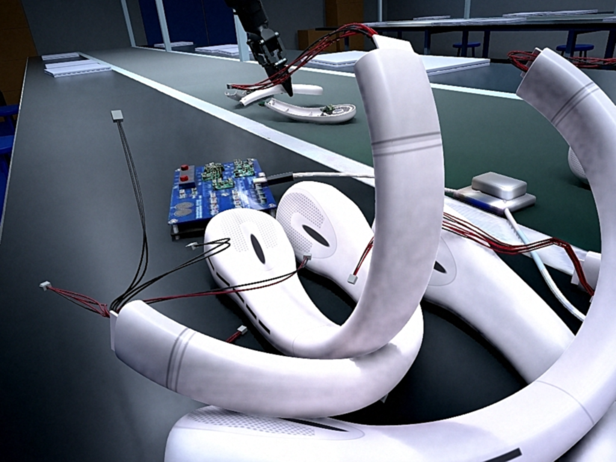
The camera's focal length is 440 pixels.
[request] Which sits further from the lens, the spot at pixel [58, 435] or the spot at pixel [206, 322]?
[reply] I'd go with the spot at pixel [206, 322].
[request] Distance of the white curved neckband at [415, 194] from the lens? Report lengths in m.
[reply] I'd estimate 0.137 m.
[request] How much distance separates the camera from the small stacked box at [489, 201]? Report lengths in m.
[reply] Close to 0.418 m.
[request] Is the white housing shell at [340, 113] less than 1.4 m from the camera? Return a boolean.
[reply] True
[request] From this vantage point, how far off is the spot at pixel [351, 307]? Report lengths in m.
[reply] The spot at pixel [351, 307] sits about 0.301 m away.
